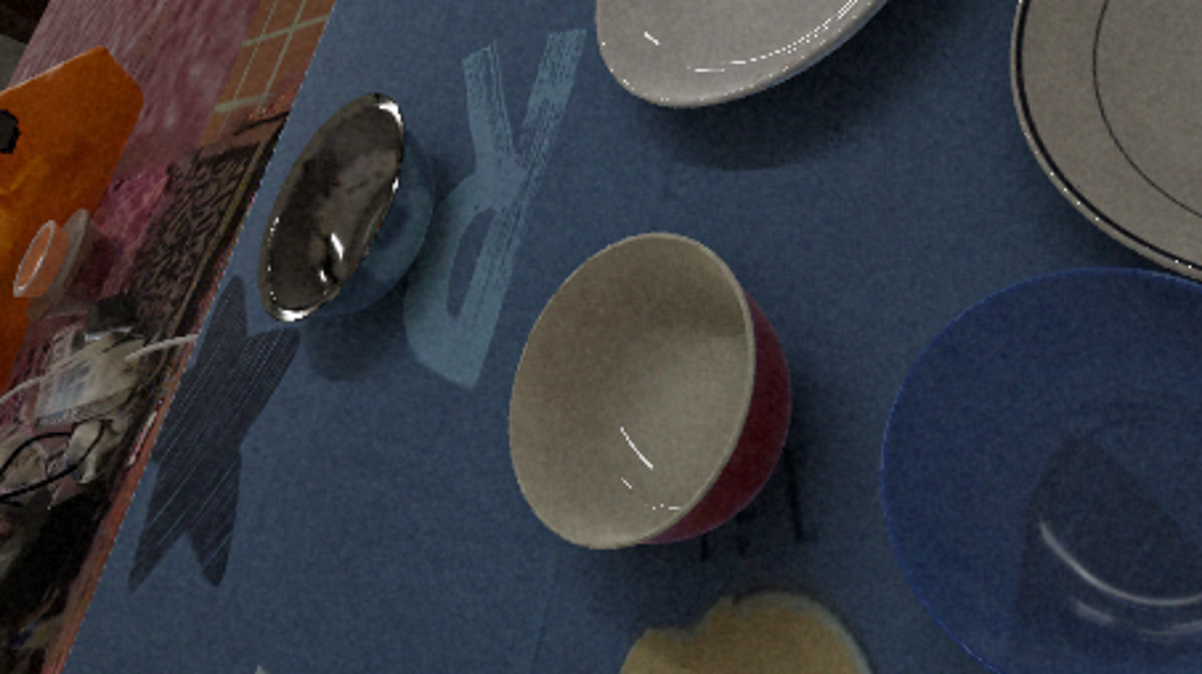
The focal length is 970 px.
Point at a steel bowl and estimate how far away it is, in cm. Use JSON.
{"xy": [380, 176], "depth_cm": 60.4}
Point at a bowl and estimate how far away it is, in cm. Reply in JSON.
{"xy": [648, 356], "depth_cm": 36.7}
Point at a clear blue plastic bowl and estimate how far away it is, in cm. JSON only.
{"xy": [1036, 471], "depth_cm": 25.9}
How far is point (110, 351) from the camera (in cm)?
103.2
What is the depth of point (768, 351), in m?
0.295
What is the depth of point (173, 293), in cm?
101.7
